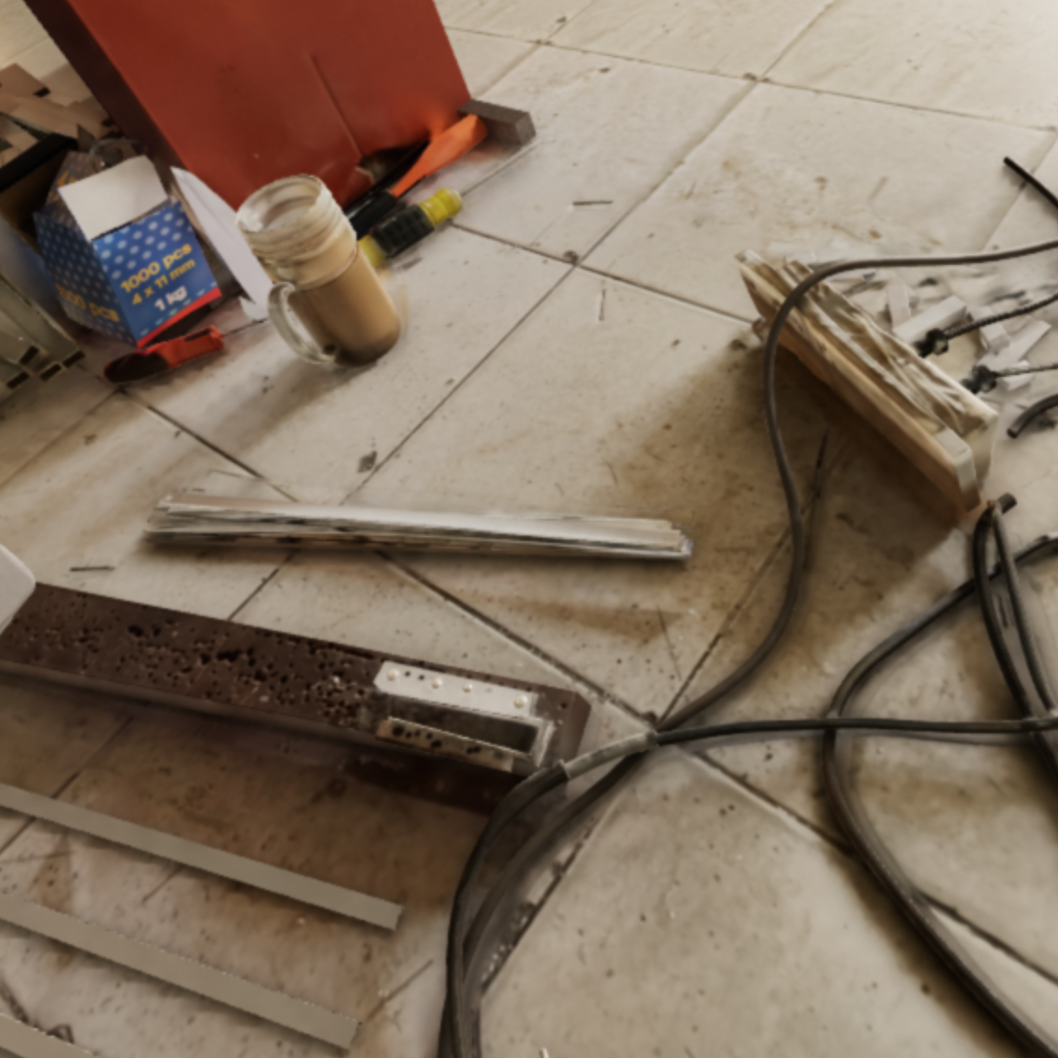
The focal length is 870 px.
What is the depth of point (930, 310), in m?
0.64
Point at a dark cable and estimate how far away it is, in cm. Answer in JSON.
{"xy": [749, 665], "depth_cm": 49.7}
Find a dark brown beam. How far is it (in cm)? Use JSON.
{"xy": [501, 706], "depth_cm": 48.4}
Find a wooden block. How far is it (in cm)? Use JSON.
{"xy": [892, 405], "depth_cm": 51.7}
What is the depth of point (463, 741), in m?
0.48
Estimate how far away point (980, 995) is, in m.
0.38
